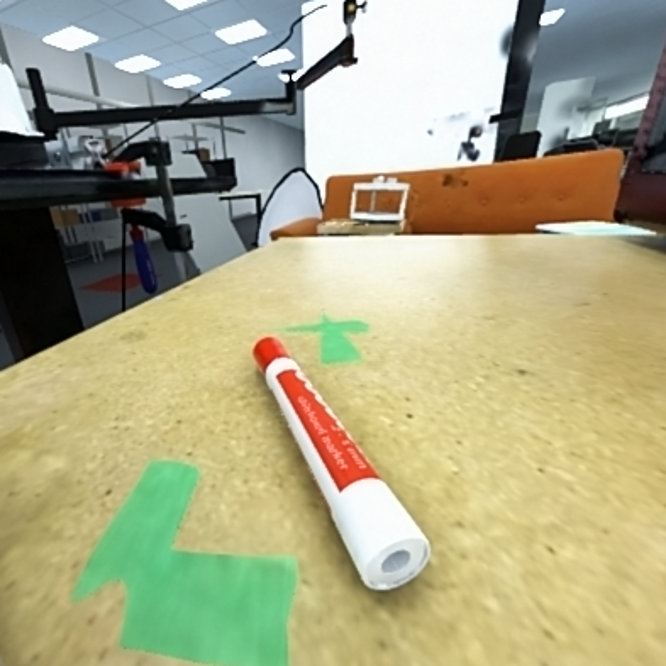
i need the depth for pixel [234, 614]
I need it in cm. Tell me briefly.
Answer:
The depth is 7.9 cm.
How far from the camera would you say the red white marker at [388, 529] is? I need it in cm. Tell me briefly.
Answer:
Looks like 8.6 cm.
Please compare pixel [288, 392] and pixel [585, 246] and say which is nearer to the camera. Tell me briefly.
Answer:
That's pixel [288, 392].
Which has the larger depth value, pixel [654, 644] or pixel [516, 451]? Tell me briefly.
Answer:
Pixel [516, 451] sits farther back.
